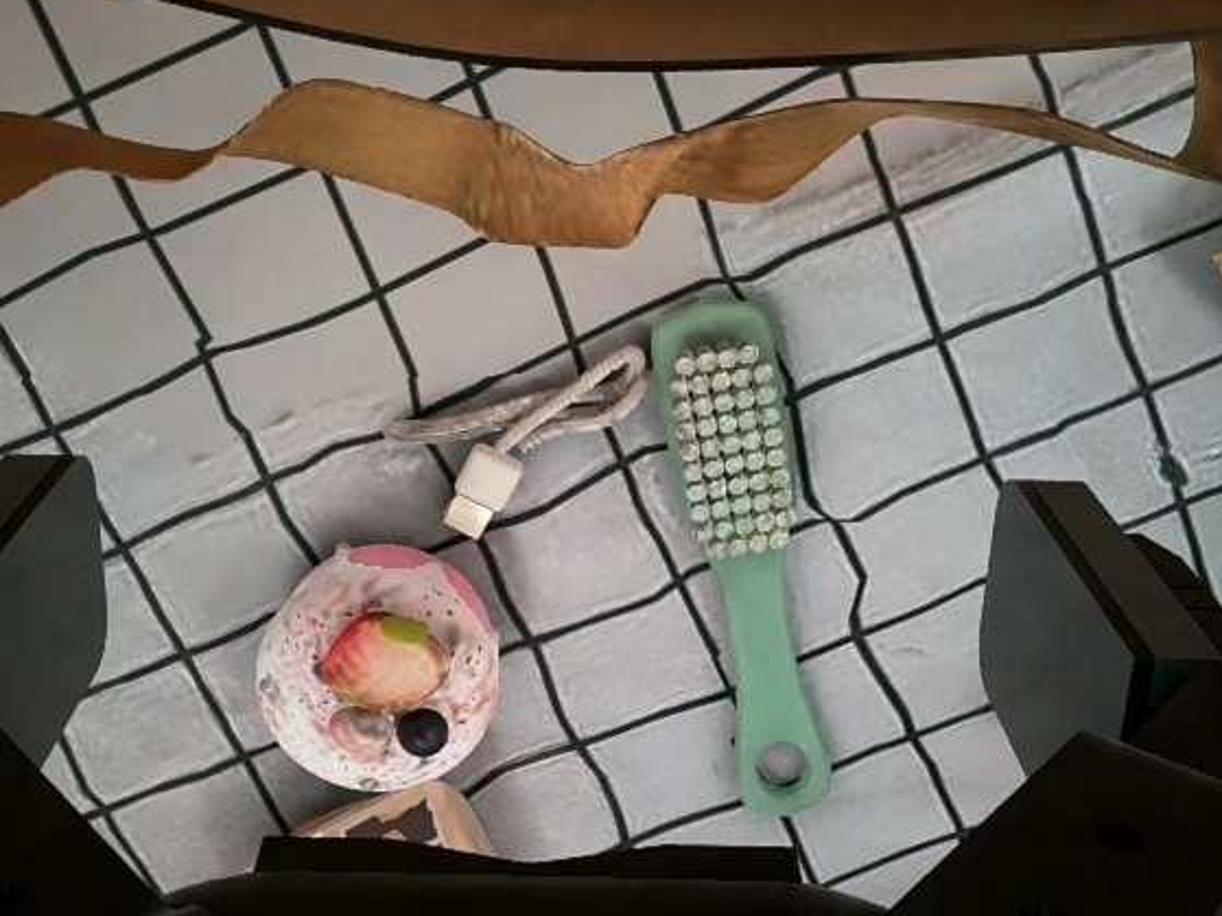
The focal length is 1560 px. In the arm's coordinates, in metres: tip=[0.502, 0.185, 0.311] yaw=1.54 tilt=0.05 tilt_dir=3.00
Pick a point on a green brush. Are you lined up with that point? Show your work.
Green brush: at (707, 436)
Spot straight below the gripper: (560, 148)
Error right in the picture ≈ 0.042 m
Error up in the picture ≈ -0.075 m
Picture right, in the arm's axes = (cos(yaw), sin(yaw)) = (cos(1.54), sin(1.54)) = (0.031, 1.000)
Picture up, in the arm's axes = (-sin(yaw), cos(yaw)) = (-1.000, 0.031)
Move = error right × picture right + error up × picture up = 0.042 × (0.031, 1.000) + (-0.075) × (-1.000, 0.031) = (0.076, 0.040) m
Target = tip + move = (0.502, 0.185) + (0.076, 0.040) = (0.578, 0.225) m
Length of the move = √(0.076² + 0.040²) = 0.086 m
Lined up (within 0.02 m)? 0.086 ≥ 0.02, so no
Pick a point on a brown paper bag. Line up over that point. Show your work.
Brown paper bag: at (541, 12)
Spot straight below the gripper: (560, 148)
Error right in the picture ≈ -0.002 m
Error up in the picture ≈ 0.048 m
Picture right, in the arm's axes = (cos(yaw), sin(yaw)) = (cos(1.54), sin(1.54)) = (0.031, 1.000)
Picture up, in the arm's axes = (-sin(yaw), cos(yaw)) = (-1.000, 0.031)
Move = error right × picture right + error up × picture up = -0.002 × (0.031, 1.000) + 0.048 × (-1.000, 0.031) = (-0.048, -0.001) m
Target = tip + move = (0.502, 0.185) + (-0.048, -0.001) = (0.454, 0.184) m
Length of the move = √((-0.048)² + (-0.001)²) = 0.048 m
Already lined up (within 0.02 m)? 0.048 ≥ 0.02, so no
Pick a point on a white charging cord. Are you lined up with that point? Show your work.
White charging cord: at (466, 506)
Spot straight below the gripper: (560, 148)
Error right in the picture ≈ -0.024 m
Error up in the picture ≈ -0.100 m
Picture right, in the arm's axes = (cos(yaw), sin(yaw)) = (cos(1.54), sin(1.54)) = (0.031, 1.000)
Picture up, in the arm's axes = (-sin(yaw), cos(yaw)) = (-1.000, 0.031)
Move = error right × picture right + error up × picture up = -0.024 × (0.031, 1.000) + (-0.100) × (-1.000, 0.031) = (0.099, -0.027) m
Target = tip + move = (0.502, 0.185) + (0.099, -0.027) = (0.601, 0.158) m
Length of the move = √(0.099² + (-0.027)²) = 0.103 m
Lined up (within 0.02 m)? 0.103 ≥ 0.02, so no
